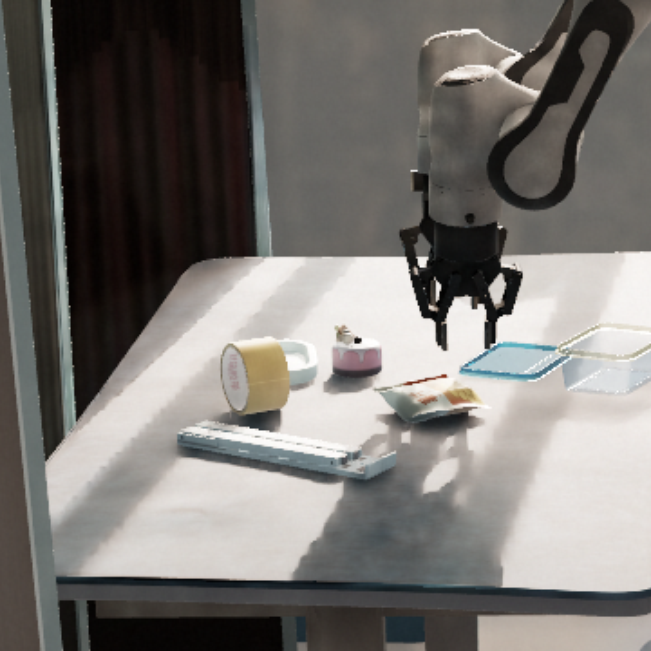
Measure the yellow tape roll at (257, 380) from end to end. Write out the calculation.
True size ≈ 8.9 cm
Edge pixels: (249, 340), (261, 412)
Size in the image = √((261 − 249)² + (412 − 340)²) = 73 px
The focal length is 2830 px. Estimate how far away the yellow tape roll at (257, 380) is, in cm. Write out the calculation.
Depth = focal length × true size / size in the image = 2830 × 8.9 / 73 = 345.0 cm
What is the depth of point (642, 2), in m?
3.148
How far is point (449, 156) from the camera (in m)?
3.279
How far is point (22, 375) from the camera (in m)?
2.301
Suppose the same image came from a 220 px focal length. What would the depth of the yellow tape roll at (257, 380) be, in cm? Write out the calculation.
Depth = focal length × true size / size in the image = 220 × 8.9 / 73 = 26.8 cm
